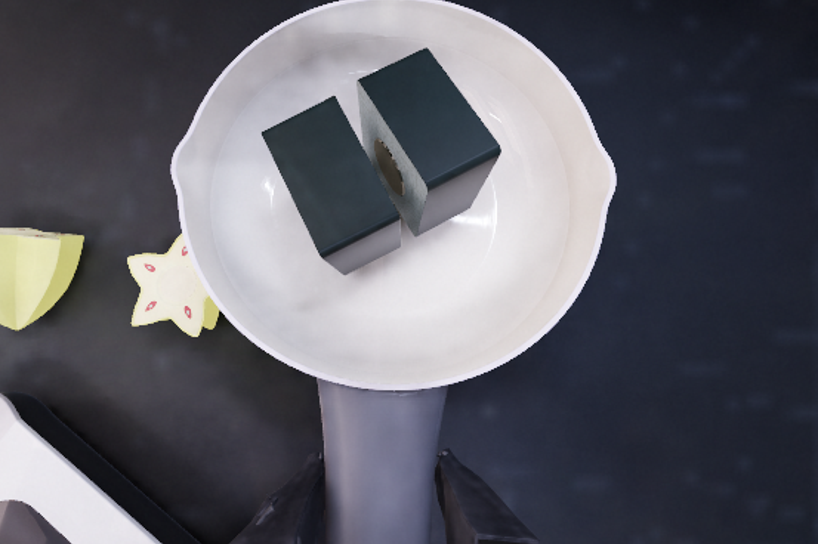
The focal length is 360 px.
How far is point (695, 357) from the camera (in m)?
0.176
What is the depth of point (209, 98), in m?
0.104
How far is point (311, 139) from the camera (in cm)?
8.8
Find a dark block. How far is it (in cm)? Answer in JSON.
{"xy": [426, 172], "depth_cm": 8.5}
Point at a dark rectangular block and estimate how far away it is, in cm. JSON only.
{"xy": [303, 148], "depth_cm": 8.8}
